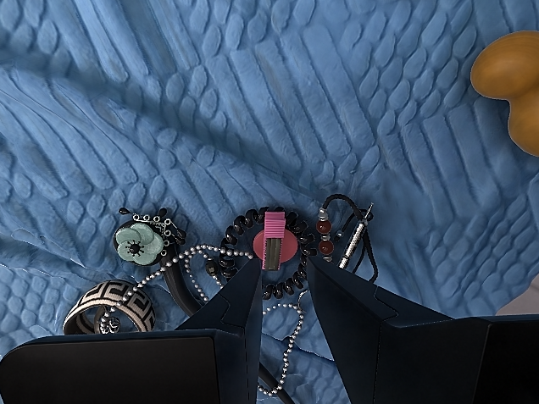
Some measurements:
The hand-frame displacement from the fingertips to the slender silver rod located at (357,235) is 41 mm right, 4 mm up and 26 mm forward.
The pink hair clip lies ahead of the gripper tips, along the gripper axis, by 29 mm.
The TCP reaches the red bead bracelet located at (321,228) after a tool-frame translation of 23 mm right, 8 mm up and 27 mm forward.
Relative to where the gripper currently aims, the black patterned band located at (107,292) lies 92 mm left and 29 mm down.
The lateral and vertical move bringing the gripper in line with pixel (519,118) is 107 mm right and 62 mm up.
Measured left/right from the fingertips, the silver bead necklace located at (213,268) sits 34 mm left.
In the pointing direction, the distance still to close between the jaws and the black patterned band located at (107,292) is 27 mm.
The separation between the fingertips and the black coil hair tie located at (280,288) measures 40 mm.
